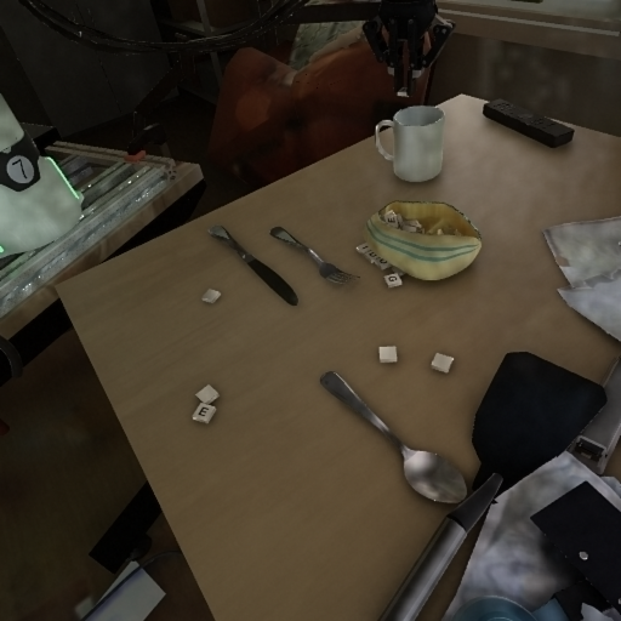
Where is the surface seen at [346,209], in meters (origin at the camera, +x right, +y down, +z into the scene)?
(0.058, -0.166, 0.760)

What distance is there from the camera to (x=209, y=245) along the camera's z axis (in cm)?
73.8

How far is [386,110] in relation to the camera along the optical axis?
1.47 meters

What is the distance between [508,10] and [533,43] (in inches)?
5.45

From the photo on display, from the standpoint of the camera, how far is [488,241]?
0.65 meters

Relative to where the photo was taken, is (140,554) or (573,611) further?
(140,554)

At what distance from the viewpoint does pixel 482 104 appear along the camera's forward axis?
97.3cm

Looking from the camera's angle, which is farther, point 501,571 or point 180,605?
point 180,605

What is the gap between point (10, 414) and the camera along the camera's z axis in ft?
5.00

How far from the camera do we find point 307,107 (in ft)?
5.05

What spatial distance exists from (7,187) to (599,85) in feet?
5.64

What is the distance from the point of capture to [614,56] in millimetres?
1431

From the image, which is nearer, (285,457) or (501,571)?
(501,571)

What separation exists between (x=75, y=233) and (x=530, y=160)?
75.9 centimetres

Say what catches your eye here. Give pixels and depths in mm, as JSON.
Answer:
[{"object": "spoon", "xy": [417, 471], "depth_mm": 428}, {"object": "black spatula", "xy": [548, 416], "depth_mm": 419}, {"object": "black remote control", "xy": [531, 125], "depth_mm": 828}, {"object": "white mug", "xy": [421, 143], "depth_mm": 736}]

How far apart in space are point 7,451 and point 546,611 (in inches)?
61.39

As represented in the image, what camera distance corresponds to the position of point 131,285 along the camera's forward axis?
690 mm

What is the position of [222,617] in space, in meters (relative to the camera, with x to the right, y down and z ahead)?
(-0.069, 0.242, 0.366)
